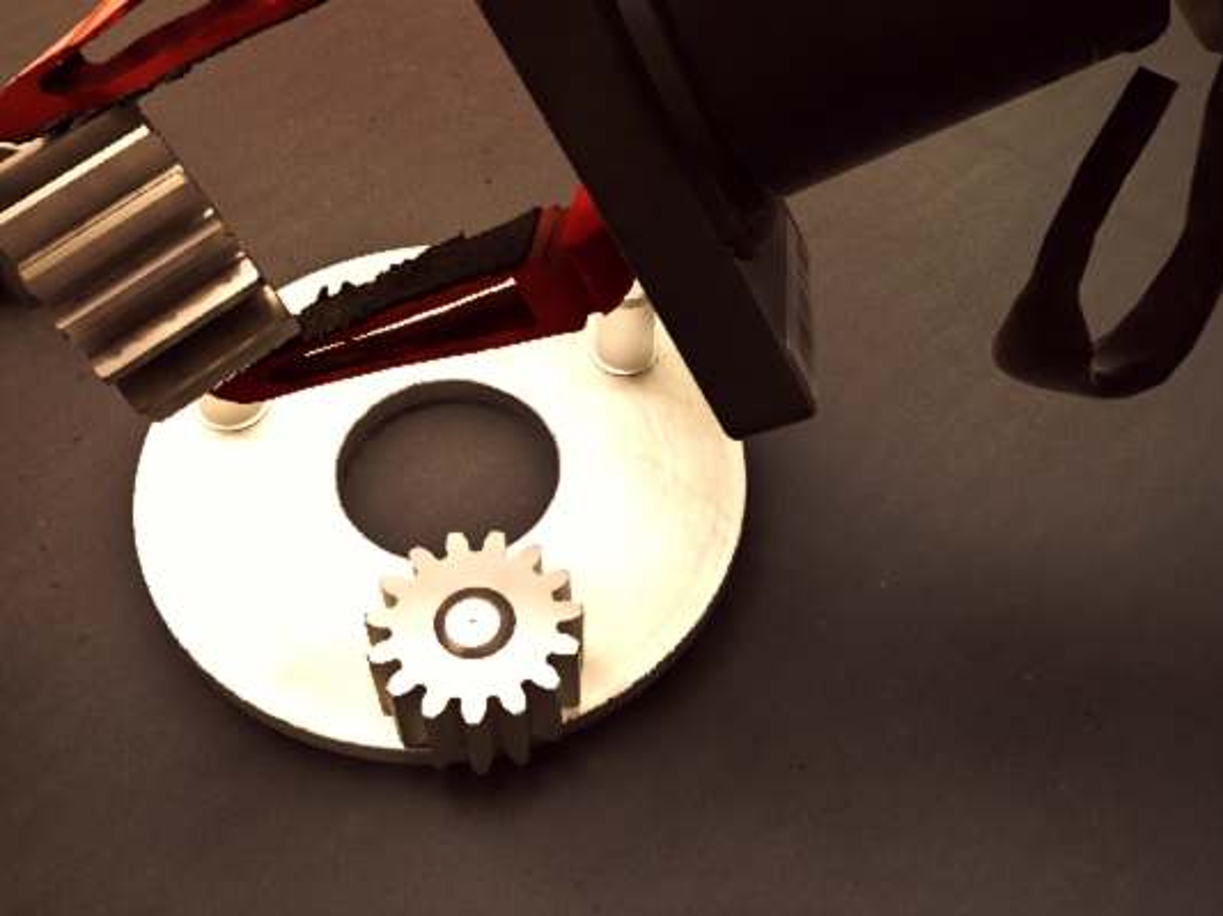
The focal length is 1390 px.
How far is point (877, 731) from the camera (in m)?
0.301
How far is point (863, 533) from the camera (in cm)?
32.9
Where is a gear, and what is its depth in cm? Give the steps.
Pixel: (106, 196)
Endpoints: (41, 138), (220, 384)
Span in pixels = sqrt((220 - 41)^2 + (384 - 138)^2) = 304 px
Actual span: about 4.1 cm
Distance = focal length * actual span / span in pixels = 1390 * 4.1 / 304 = 18.7 cm
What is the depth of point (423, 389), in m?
0.334
